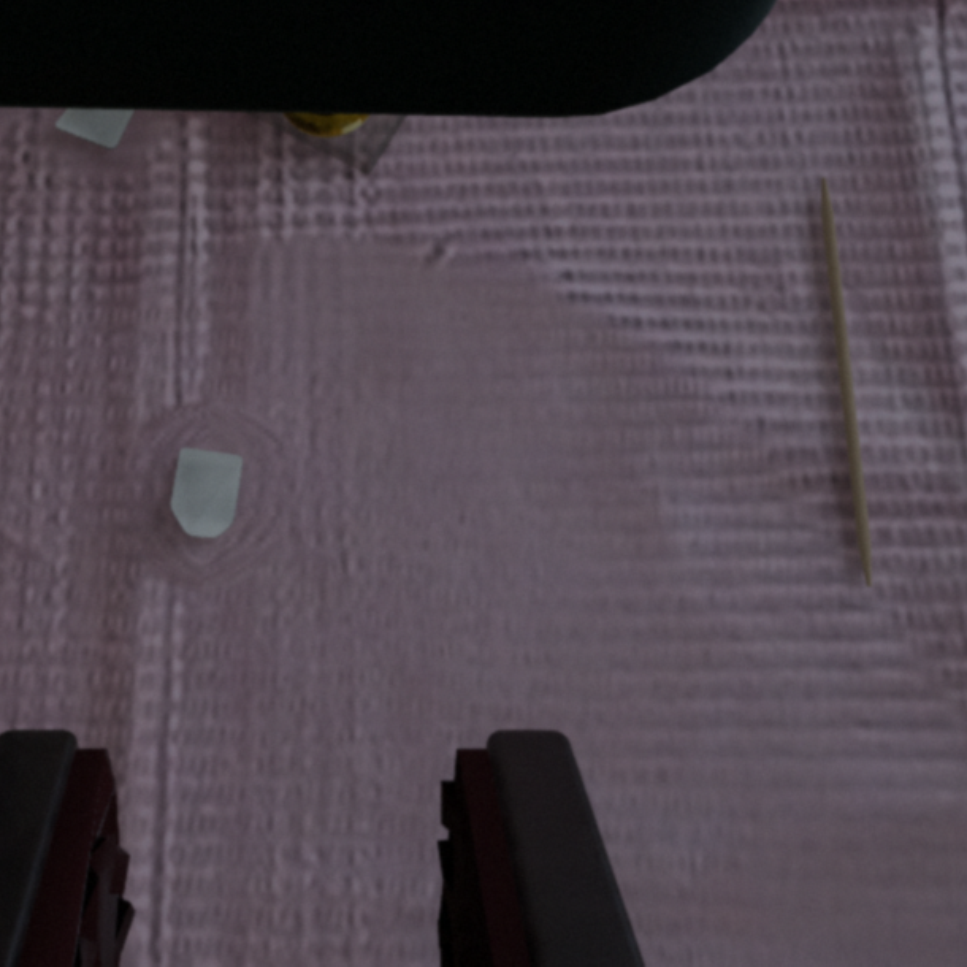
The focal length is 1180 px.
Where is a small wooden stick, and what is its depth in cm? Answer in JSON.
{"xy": [839, 332], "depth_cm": 17.2}
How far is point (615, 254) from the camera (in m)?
0.179
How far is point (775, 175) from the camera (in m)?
0.181
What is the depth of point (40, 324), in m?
0.181
